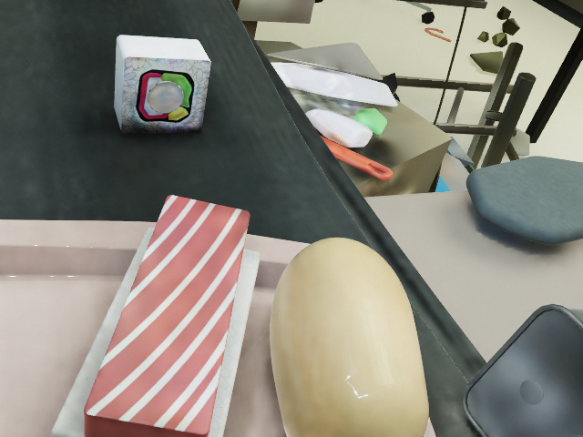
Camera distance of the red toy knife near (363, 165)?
About 29.4 inches from the camera.
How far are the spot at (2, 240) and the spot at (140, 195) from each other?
It comes to 2.4 inches.
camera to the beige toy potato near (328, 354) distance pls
Around 5.4 inches.
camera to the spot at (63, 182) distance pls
The camera is 8.9 inches from the spot at (63, 182).
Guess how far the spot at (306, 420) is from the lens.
Estimated at 5.3 inches.
